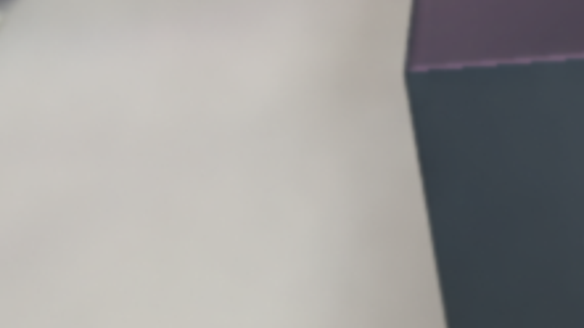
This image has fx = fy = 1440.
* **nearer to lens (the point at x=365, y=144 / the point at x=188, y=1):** the point at x=365, y=144
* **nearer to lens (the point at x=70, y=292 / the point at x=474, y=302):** the point at x=474, y=302
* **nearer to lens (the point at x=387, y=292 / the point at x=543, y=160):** the point at x=543, y=160
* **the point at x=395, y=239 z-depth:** 279 millimetres
